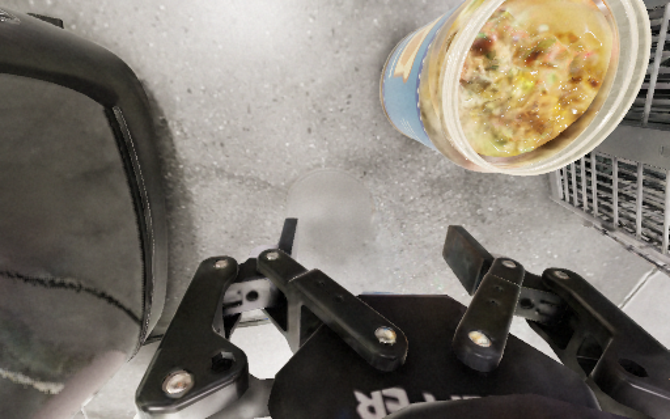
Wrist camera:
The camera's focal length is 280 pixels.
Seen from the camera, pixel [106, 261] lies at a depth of 0.171 m.
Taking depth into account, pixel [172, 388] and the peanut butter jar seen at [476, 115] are 0.133 m apart.
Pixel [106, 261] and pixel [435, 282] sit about 0.266 m from each other.
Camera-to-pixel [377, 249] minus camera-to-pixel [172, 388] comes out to 0.201 m.
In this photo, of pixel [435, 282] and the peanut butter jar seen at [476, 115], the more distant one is pixel [435, 282].
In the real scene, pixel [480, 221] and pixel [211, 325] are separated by 0.244 m, point to point.
